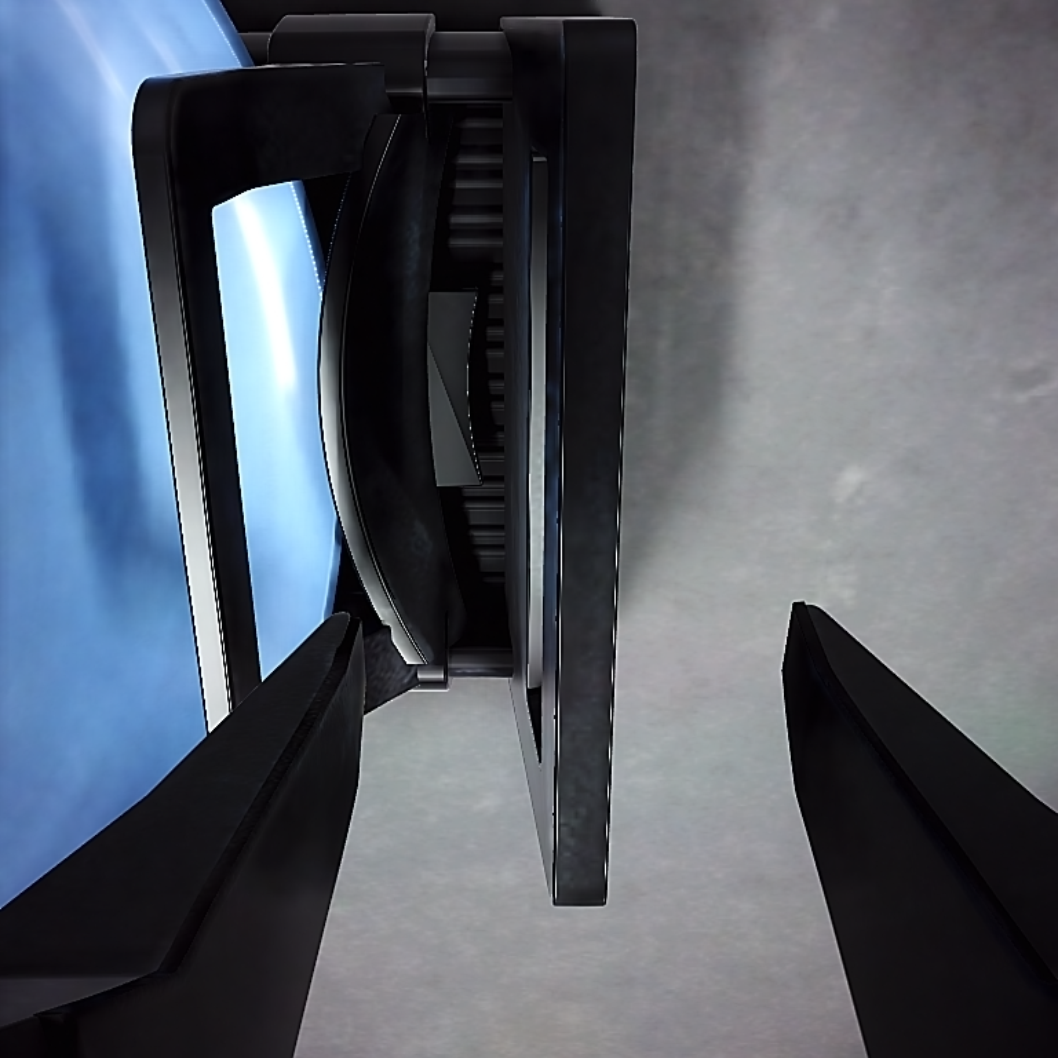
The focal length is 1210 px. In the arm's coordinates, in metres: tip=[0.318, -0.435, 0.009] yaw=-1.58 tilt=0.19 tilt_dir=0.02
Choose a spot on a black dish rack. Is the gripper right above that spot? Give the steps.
Black dish rack: pixel (500, 387)
Going straight down, the gripper lands at: (569, 579)
Error right in the picture ≈ -0.010 m
Error up in the picture ≈ 0.004 m
Picture right, in the arm's axes = (cos(yaw), sin(yaw)) = (cos(-1.58), sin(-1.58)) = (-0.009, -1.000)
Picture up, in the arm's axes = (-sin(yaw), cos(yaw)) = (1.000, -0.009)
Move = error right × picture right + error up × picture up = -0.010 × (-0.009, -1.000) + 0.004 × (1.000, -0.009) = (0.004, 0.010) m
New position = tip + move = (0.318, -0.435) + (0.004, 0.010) = (0.322, -0.425) m
Distance to move = √(0.004² + 0.010²) = 0.011 m
Lined up (within 0.02 m)? 0.011 < 0.02, so yes
